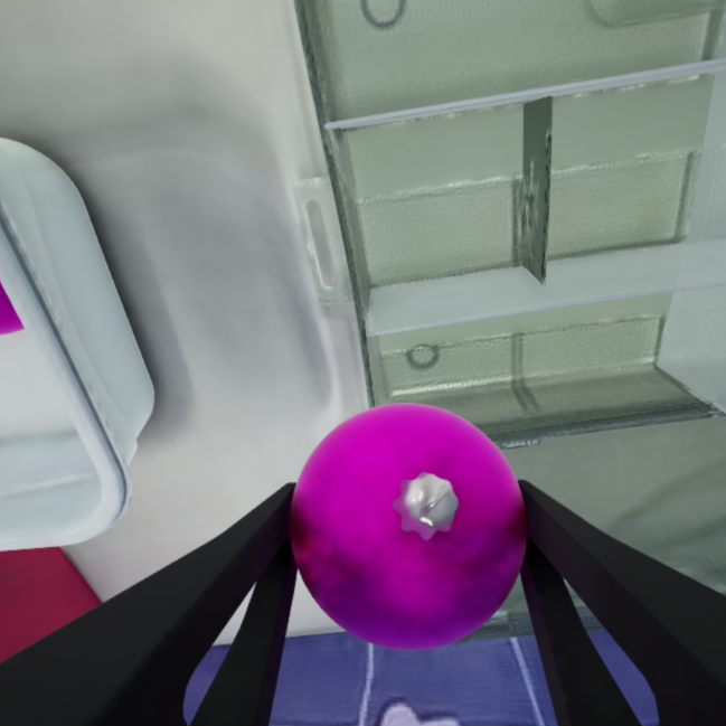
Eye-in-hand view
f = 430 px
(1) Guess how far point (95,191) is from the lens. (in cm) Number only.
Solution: 18.8
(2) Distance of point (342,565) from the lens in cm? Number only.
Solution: 8.3
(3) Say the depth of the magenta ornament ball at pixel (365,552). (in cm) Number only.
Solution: 8.1
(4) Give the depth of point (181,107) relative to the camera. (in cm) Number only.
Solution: 17.5
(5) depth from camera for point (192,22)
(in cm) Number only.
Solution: 16.4
